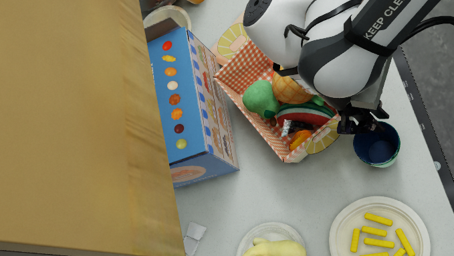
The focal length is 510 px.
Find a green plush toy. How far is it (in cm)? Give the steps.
Location: (269, 107)
Edges: (247, 88), (279, 109)
Span in pixels = sqrt((279 - 247)^2 + (109 - 88)^2) = 38 px
Actual span ≈ 7.8 cm
Distance from the camera = focal length * actual span / span in pixels = 510 * 7.8 / 38 = 104.7 cm
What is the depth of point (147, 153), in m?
0.575
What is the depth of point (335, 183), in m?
1.015
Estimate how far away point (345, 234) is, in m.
0.981
